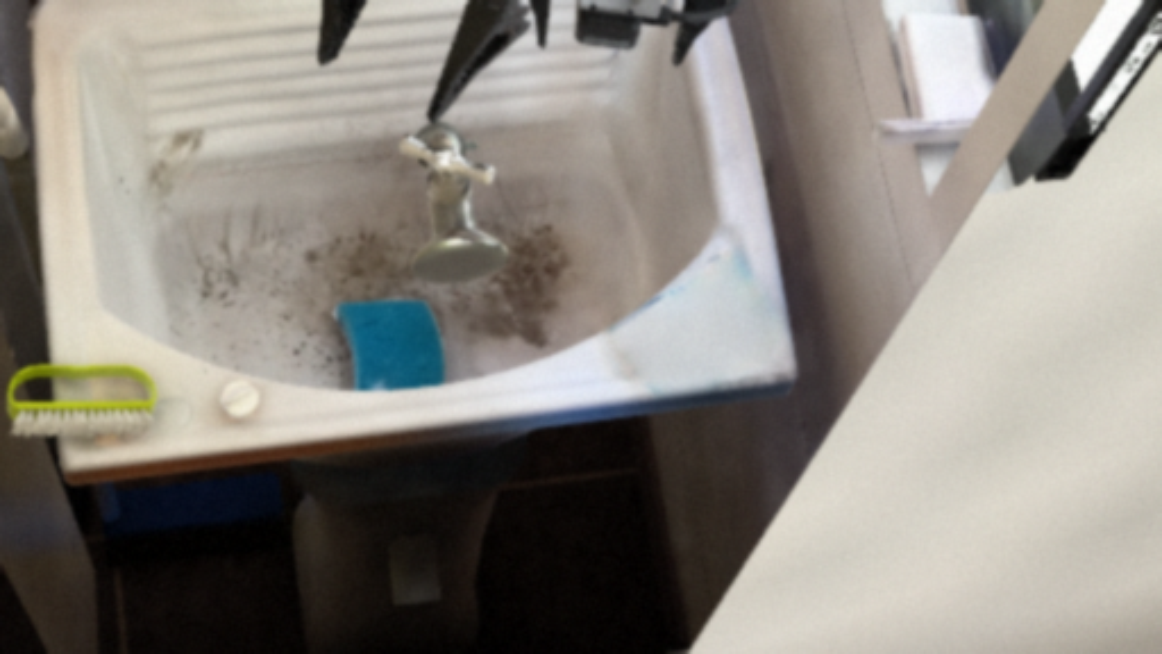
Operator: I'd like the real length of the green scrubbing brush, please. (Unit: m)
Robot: 0.10 m
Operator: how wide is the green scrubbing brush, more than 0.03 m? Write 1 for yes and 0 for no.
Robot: 1
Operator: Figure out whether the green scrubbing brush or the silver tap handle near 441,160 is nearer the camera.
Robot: the silver tap handle
